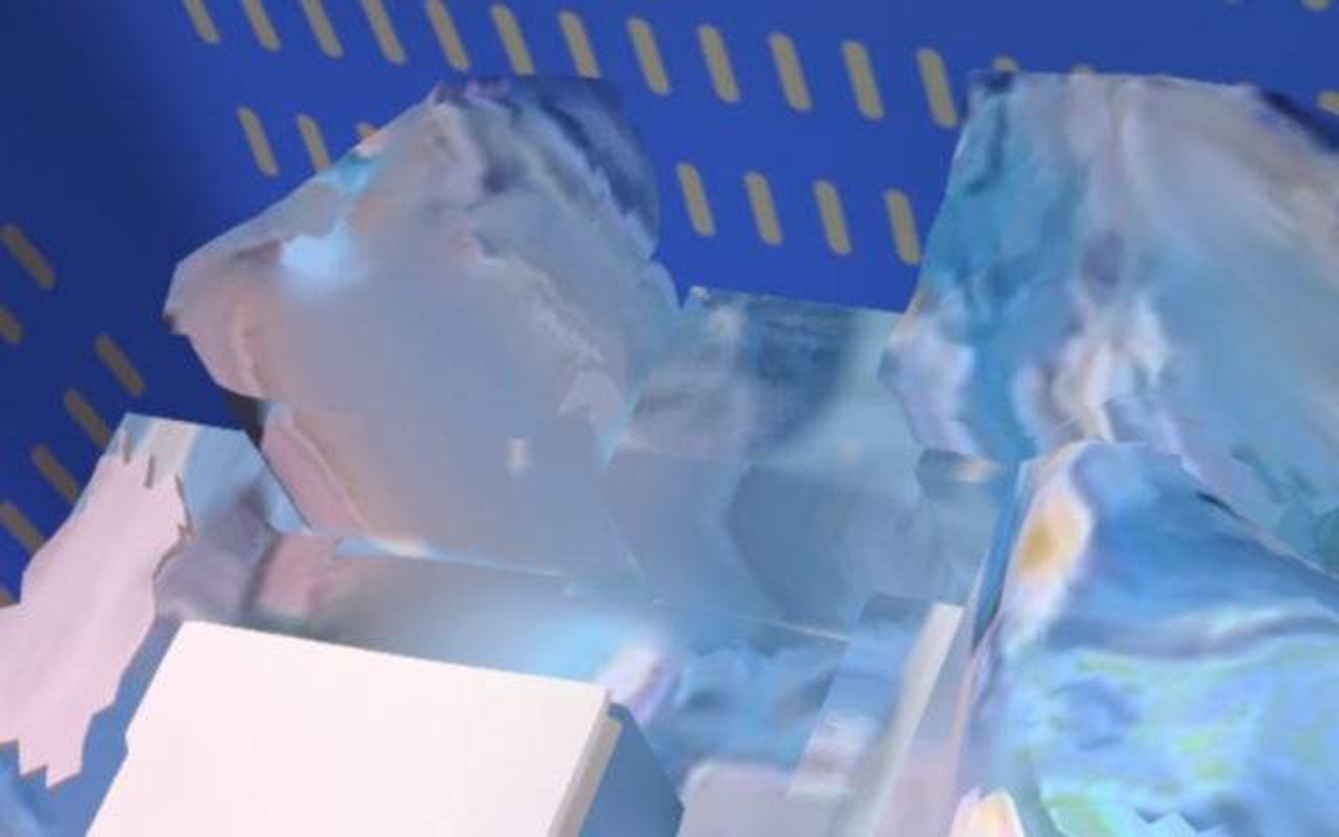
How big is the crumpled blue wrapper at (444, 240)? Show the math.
Real size ≈ 11.6 cm
Endpoints: (261, 213), (644, 271)
Size in pixels = √((644 - 261)² + (271 - 213)²) = 387 px
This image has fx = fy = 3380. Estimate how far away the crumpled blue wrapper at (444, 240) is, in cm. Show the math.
Distance = focal length · real size / size in pixels = 3380 · 11.6 / 387 = 101.3 cm
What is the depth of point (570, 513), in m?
1.013
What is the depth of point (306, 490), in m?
1.068
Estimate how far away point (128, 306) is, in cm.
113.2
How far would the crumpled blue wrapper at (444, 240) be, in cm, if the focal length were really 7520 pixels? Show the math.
Distance = focal length · real size / size in pixels = 7520 · 11.6 / 387 = 225.4 cm
